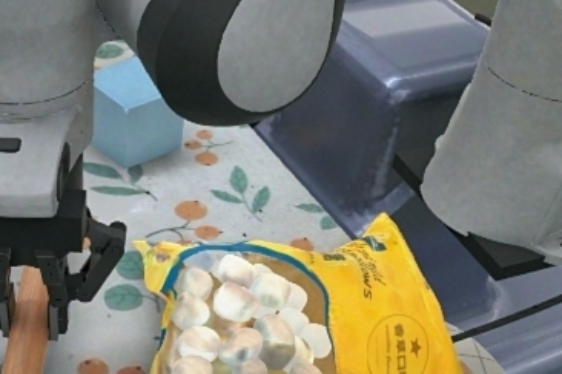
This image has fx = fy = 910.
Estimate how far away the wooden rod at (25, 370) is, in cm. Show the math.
Physical span ~ 2.6 cm
Opposite edges: (3, 366), (41, 373)
Span in pixels = sqrt((41 - 3)**2 + (373 - 366)**2) = 39 px
Depth = focal length * physical span / span in pixels = 910 * 2.6 / 39 = 60.7 cm
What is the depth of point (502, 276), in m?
0.780
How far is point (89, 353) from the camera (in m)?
0.684
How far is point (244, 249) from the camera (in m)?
0.686
